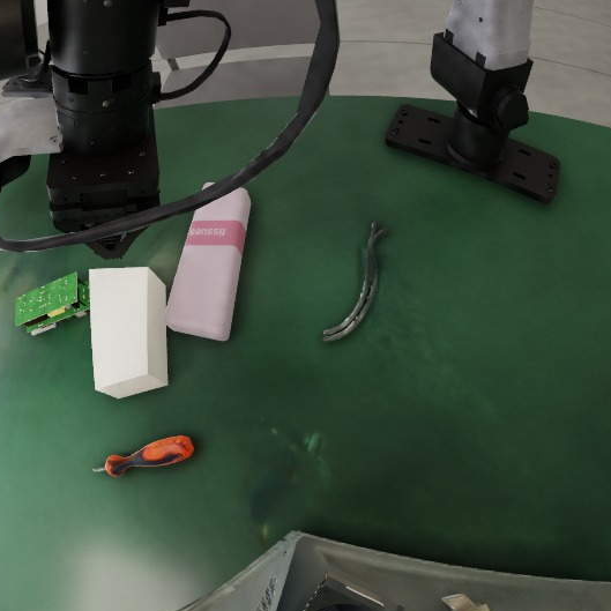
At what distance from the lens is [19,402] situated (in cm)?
38.8

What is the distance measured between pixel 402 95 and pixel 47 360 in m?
1.596

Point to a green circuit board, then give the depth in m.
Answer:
[56,295], 0.395 m

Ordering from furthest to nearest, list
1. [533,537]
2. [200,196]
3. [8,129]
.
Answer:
[533,537], [8,129], [200,196]

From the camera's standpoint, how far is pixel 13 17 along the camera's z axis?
12.5cm

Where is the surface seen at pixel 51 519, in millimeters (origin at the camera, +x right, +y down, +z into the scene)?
(-249, 209, 334)

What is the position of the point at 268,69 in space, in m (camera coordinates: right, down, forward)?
(-0.081, -0.596, 0.971)

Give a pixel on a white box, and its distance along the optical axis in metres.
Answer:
(116,367), 0.344 metres

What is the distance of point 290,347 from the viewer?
14.95 inches

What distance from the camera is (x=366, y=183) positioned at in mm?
443

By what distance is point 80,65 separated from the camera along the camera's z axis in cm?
16.5

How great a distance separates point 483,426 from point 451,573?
0.409ft

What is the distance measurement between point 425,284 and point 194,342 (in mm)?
222

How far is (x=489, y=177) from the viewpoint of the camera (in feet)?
1.385

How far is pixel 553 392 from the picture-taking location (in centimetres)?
33.5

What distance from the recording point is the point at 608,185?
1.362 feet

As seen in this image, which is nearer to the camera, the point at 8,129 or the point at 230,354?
the point at 8,129

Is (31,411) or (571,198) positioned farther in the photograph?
(571,198)

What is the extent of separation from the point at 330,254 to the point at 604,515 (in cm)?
35.7
